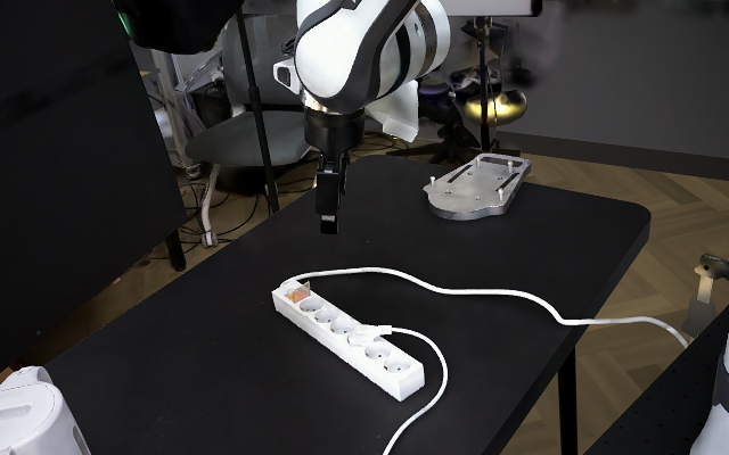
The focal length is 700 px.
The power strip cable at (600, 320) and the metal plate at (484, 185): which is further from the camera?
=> The metal plate
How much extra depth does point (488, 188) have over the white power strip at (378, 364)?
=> 46.4 centimeters
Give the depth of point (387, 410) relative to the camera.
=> 97.1 centimeters
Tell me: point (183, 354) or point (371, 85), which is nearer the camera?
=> Point (371, 85)
